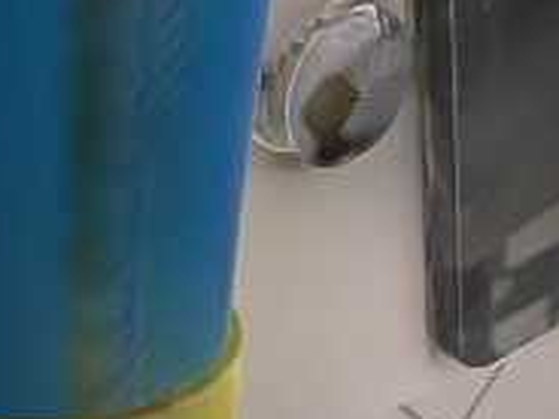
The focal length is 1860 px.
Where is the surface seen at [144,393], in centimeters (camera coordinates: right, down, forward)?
(-1.1, 1.5, 15.0)

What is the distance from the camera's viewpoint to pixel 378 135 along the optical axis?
28.9cm

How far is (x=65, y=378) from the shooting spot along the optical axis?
0.15 metres

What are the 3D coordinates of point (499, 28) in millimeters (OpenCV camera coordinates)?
(35, -29, 304)

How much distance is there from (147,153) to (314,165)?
147 millimetres

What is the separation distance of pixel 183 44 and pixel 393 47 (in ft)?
0.49

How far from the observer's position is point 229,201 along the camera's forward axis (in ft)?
0.49

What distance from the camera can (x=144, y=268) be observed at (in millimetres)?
145

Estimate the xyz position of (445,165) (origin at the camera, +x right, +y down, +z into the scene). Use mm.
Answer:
(27, -7, 310)

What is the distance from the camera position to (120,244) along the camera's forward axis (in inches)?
5.61

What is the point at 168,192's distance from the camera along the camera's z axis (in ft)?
0.47

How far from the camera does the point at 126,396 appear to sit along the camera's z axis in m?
0.15

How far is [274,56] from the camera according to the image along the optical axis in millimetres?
279

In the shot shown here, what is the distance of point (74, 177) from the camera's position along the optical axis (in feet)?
0.45
